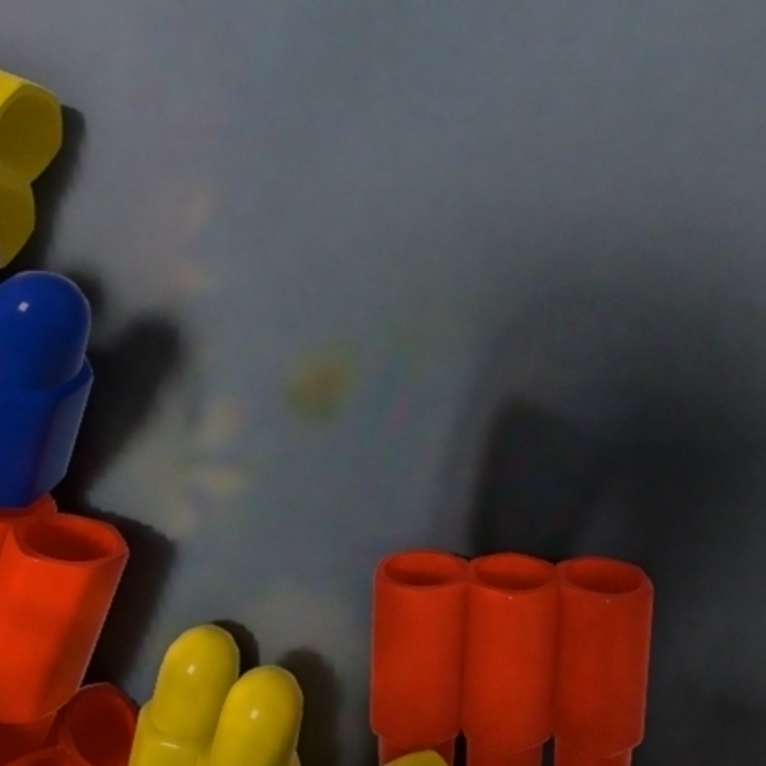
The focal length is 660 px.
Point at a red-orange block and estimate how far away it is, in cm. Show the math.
Position in the image: (499, 675)
Edge pixels: (371, 672), (645, 691)
Apparent size = sqrt((645 - 371)^2 + (691 - 672)^2) = 275 px
Actual size: about 4.1 cm
Depth = focal length * actual size / apparent size = 660 * 4.1 / 275 = 9.8 cm
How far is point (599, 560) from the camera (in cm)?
10.9
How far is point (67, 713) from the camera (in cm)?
10.2
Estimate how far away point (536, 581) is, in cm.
10.8
